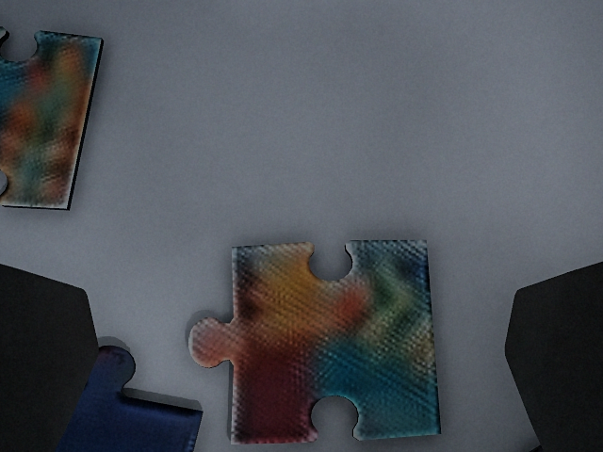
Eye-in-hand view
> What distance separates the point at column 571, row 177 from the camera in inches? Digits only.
6.2
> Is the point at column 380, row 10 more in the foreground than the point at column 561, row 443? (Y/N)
N
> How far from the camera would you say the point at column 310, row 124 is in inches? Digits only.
6.4
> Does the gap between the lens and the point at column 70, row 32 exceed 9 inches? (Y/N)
N
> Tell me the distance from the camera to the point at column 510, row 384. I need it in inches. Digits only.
5.7
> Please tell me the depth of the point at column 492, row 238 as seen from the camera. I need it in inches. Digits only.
6.1
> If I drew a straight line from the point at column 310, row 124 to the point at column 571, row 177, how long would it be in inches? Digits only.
2.6
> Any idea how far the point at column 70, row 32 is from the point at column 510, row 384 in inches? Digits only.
5.6
